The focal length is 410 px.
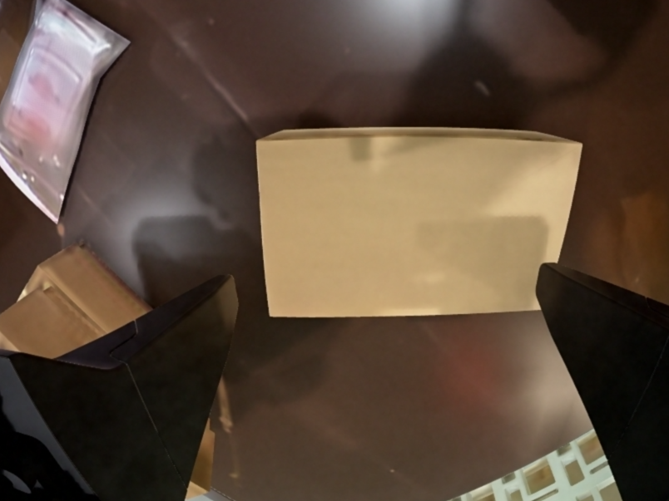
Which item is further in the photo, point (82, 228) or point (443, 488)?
point (443, 488)

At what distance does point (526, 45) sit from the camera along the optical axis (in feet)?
0.548

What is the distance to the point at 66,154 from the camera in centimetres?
19.4

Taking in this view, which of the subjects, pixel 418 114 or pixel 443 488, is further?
pixel 443 488

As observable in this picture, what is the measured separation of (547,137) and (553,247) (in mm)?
48

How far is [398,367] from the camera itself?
258 millimetres

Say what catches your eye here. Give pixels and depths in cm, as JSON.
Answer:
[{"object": "brown box", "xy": [400, 216], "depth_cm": 15.9}]

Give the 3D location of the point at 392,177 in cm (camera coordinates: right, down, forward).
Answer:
(2.2, -2.8, 15.1)

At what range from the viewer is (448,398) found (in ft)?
0.890

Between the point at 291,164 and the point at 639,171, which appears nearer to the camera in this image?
the point at 291,164

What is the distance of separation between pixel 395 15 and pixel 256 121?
8.5 cm

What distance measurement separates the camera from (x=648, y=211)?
0.663 feet

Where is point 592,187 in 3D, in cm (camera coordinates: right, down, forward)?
(14.7, -3.6, 19.8)

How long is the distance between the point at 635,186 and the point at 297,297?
0.679 ft

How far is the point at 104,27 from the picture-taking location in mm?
165

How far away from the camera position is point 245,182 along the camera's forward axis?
0.205 metres

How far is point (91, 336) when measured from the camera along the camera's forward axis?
18.5 cm

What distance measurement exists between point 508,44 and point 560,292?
0.450ft
